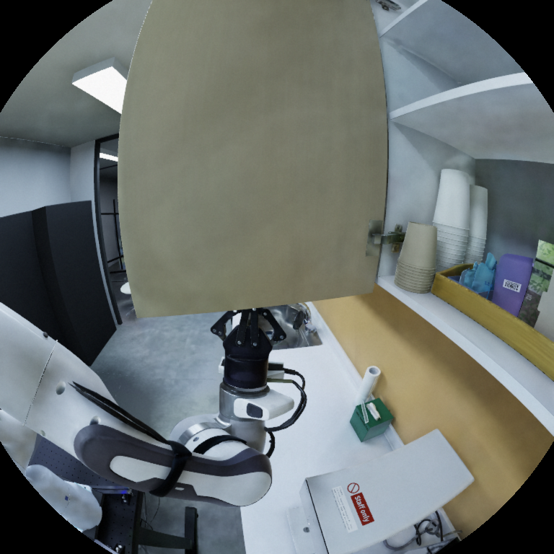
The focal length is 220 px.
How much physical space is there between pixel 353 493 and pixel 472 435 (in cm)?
38.2

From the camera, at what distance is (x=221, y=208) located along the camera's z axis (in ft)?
0.86

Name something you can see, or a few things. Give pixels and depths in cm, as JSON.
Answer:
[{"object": "open cabinet door", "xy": [281, 156], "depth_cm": 25.9}, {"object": "white cup", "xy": [456, 200], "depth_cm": 28.2}, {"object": "wooden tray", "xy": [502, 321], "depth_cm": 16.9}, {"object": "green tissue box", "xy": [370, 427], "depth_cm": 61.4}]

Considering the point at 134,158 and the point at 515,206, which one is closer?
the point at 134,158

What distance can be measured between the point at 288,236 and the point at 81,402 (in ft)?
1.02

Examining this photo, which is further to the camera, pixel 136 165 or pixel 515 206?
pixel 515 206

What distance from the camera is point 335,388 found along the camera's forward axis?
95.0cm

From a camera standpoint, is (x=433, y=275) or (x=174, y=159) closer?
(x=174, y=159)

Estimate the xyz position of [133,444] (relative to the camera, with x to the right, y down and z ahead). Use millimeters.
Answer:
(-127, 148, 126)

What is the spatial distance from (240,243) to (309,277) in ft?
0.38

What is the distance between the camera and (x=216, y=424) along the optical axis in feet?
0.96

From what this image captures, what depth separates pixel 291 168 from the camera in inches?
10.57

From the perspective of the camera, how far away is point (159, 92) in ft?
0.60

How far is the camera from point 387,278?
37.0 centimetres

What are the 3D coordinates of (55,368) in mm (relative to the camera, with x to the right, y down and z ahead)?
(-206, 85, 118)

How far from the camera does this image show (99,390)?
0.498ft

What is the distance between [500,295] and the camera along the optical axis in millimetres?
223

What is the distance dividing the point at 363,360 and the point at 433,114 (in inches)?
38.48
